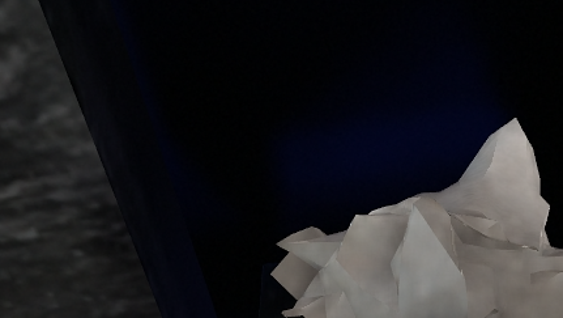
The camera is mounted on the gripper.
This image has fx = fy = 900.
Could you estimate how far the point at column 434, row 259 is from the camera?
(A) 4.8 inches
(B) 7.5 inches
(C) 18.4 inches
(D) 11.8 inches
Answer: A
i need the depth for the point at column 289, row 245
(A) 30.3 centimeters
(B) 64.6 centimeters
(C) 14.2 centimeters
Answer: C
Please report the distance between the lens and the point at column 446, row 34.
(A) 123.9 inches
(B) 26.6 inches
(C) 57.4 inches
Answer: B
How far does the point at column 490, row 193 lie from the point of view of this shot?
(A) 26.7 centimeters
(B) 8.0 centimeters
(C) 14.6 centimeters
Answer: C
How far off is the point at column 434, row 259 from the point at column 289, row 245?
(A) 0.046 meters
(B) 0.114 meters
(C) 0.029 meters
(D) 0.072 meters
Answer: C
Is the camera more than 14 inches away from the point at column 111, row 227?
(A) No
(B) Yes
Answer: A
